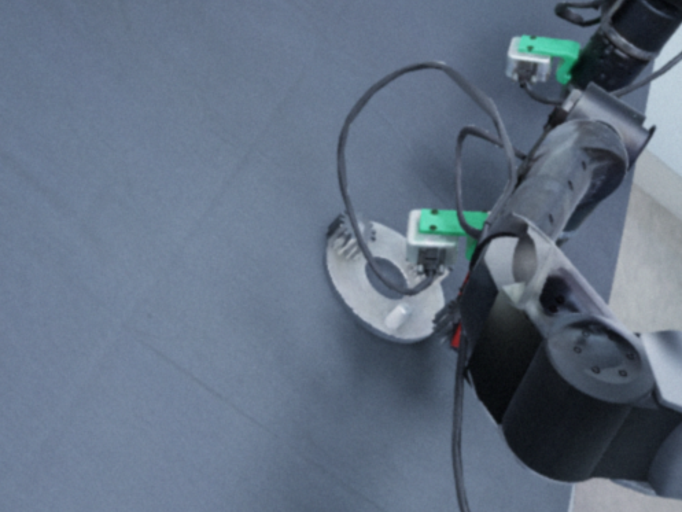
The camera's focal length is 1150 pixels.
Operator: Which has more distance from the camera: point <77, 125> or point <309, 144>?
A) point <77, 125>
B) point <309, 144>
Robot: B
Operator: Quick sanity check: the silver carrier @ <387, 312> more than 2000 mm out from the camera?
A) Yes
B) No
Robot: B
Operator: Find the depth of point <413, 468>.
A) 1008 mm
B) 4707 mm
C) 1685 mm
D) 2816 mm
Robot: A
